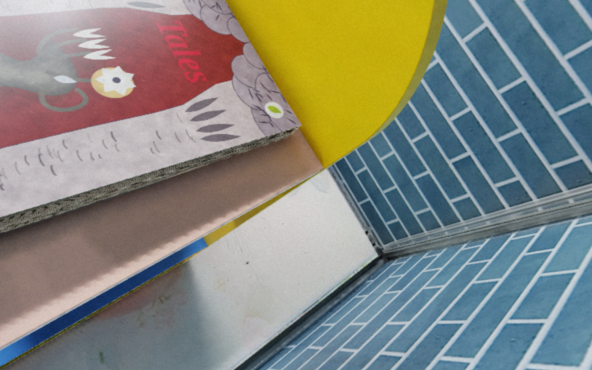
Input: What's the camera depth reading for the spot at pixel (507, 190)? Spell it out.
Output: fifty-nine centimetres
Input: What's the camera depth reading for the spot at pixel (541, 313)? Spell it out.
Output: thirty-six centimetres
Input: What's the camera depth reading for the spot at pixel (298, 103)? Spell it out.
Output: twenty-two centimetres
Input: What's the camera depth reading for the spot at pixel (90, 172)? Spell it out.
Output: fourteen centimetres
